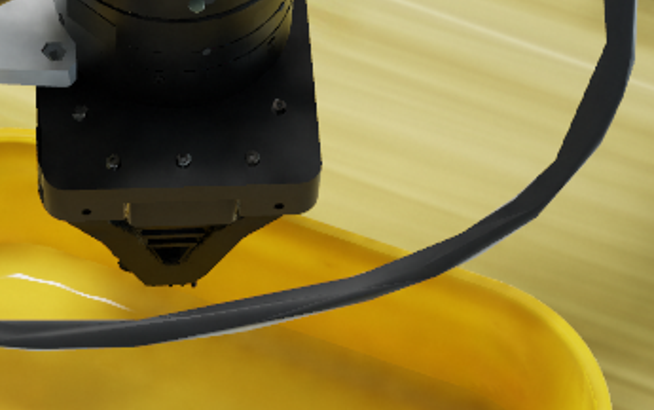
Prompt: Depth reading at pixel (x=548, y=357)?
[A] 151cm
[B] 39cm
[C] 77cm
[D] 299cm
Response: [C] 77cm

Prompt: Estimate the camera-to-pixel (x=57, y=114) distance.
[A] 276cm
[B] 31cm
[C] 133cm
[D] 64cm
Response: [D] 64cm

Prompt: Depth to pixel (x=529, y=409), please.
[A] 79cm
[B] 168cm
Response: [A] 79cm

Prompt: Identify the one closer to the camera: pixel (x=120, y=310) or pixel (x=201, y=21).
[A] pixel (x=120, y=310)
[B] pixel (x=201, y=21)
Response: [B] pixel (x=201, y=21)

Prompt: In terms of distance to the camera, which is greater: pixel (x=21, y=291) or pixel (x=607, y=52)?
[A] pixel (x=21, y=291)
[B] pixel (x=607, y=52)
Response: [A] pixel (x=21, y=291)

